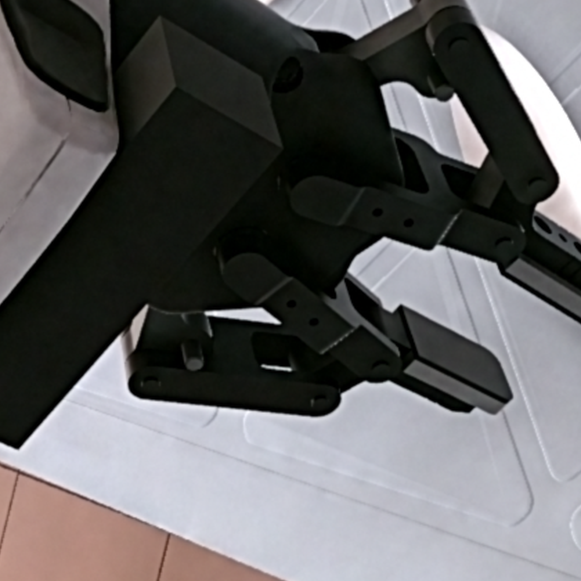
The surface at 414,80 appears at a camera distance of 38.4 cm.
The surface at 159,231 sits 30.7 cm from the camera.
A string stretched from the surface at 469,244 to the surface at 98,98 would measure 14.3 cm.
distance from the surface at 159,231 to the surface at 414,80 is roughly 10.2 cm
